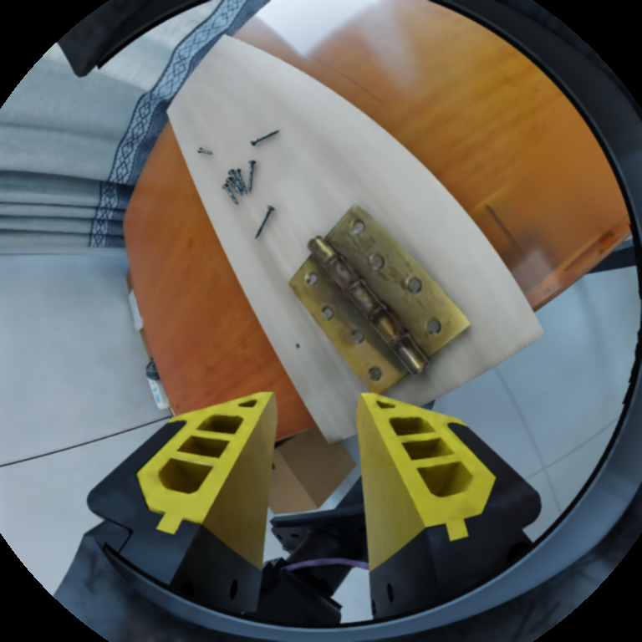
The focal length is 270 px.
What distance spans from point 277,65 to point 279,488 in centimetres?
113.3

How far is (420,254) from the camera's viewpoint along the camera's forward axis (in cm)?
14.2

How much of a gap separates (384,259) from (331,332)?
5.9cm

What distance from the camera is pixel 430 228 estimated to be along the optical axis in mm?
137

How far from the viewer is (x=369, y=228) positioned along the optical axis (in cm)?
15.4

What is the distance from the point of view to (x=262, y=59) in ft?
0.61

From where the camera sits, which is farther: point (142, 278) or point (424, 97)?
point (142, 278)

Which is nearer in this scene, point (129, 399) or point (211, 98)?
point (211, 98)

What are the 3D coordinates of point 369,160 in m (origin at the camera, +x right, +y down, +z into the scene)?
(0.032, -0.104, 0.149)

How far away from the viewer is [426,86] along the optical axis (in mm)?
146

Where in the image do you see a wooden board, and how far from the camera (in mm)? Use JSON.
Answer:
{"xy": [314, 145], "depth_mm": 168}

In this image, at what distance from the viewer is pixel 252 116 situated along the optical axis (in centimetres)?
19.8

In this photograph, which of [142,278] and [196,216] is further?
[142,278]

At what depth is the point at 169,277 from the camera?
36.2 cm

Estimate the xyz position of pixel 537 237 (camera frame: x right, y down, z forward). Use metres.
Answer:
(0.144, -0.055, 0.128)

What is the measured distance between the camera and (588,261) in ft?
0.36

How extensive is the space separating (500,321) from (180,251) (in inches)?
15.14

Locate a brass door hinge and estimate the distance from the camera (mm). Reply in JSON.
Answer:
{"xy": [382, 313], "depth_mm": 148}

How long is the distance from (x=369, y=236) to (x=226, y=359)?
0.22 metres
